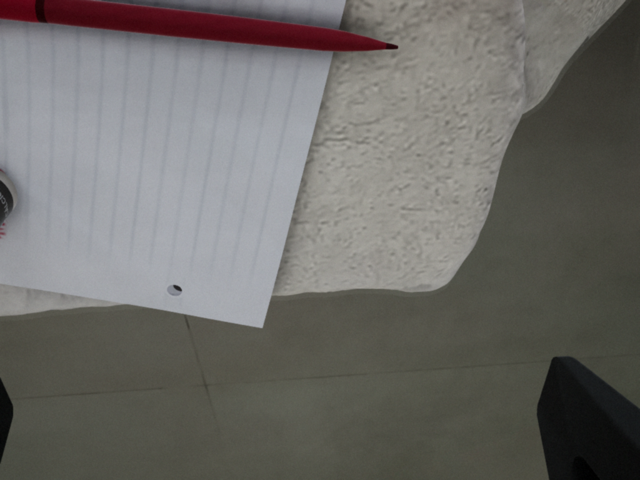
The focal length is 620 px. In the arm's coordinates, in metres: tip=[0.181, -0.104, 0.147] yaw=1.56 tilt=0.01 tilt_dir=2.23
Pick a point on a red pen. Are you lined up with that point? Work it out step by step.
Red pen: pixel (210, 30)
Spot straight below the gripper: (293, 89)
Error right in the image ≈ -0.024 m
Error up in the image ≈ 0.022 m
Image right, in the arm's axes = (cos(yaw), sin(yaw)) = (cos(1.56), sin(1.56)) = (0.011, 1.000)
Image up, in the arm's axes = (-sin(yaw), cos(yaw)) = (-1.000, 0.011)
Move = error right · image right + error up · image up = -0.024 · (0.011, 1.000) + 0.022 · (-1.000, 0.011) = (-0.022, -0.024) m
Goal = tip + move = (0.181, -0.104) + (-0.022, -0.024) = (0.159, -0.128) m
Length of the move = √((-0.022)² + (-0.024)²) = 0.033 m
Lined up (within 0.02 m)? 0.033 ≥ 0.02, so no
